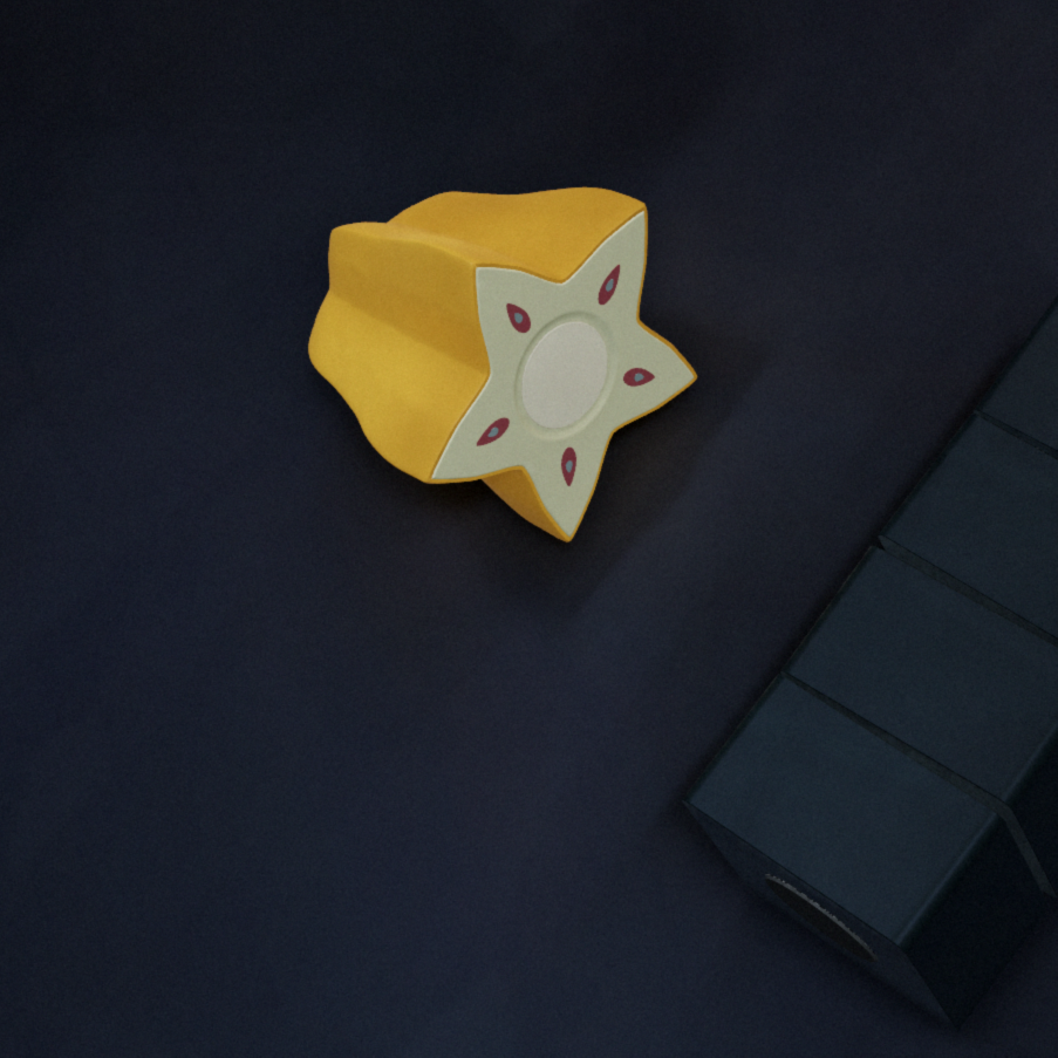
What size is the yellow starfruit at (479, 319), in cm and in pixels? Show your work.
Actual span ≈ 5.6 cm
Edge pixels: (328, 256), (670, 399)
Apparent span = √((670 - 328)² + (399 - 256)²) = 371 px
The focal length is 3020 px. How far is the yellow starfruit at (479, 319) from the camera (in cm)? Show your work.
Depth = focal length · actual span / apparent span = 3020 · 5.6 / 371 = 45.6 cm
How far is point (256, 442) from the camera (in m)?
0.48
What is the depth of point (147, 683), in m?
0.47
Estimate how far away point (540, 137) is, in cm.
49.3
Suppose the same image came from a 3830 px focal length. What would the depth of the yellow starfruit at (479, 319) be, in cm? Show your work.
Depth = focal length · actual span / apparent span = 3830 · 5.6 / 371 = 57.8 cm
